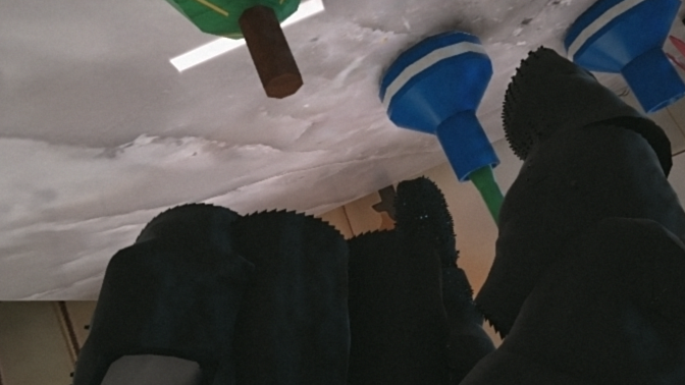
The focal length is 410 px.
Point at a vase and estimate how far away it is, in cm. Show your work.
Position in the image: (442, 78)
Edges: (416, 43), (479, 167)
Size in pixels = √((479 − 416)² + (167 − 43)²) = 139 px
Actual size ≈ 9.7 cm
Depth = focal length × actual size / size in pixels = 410 × 9.7 / 139 = 28.6 cm
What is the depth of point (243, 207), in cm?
45.4
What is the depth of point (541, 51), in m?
0.09
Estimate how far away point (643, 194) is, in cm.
5.3
